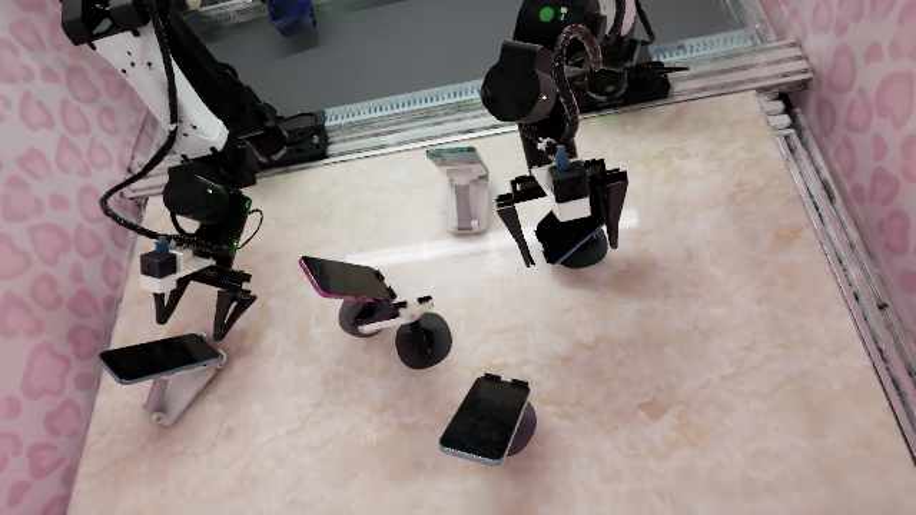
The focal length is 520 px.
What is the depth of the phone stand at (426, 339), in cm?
76.1
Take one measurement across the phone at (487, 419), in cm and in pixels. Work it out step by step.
Actual size ~ 7.4 cm
Endpoints: (458, 408), (516, 431)
Size in the image = sqrt((516 - 458)**2 + (431 - 408)**2) = 62 px
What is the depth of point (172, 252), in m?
0.664
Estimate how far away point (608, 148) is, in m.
0.844
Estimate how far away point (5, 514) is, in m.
0.724
